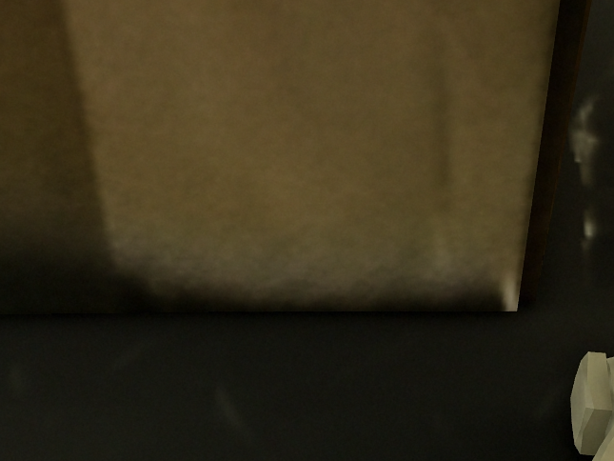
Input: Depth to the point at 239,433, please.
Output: ~14.7cm
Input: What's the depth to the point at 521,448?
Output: ~14.5cm
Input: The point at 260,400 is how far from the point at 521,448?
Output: ~3.9cm
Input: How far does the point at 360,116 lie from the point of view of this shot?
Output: ~13.7cm
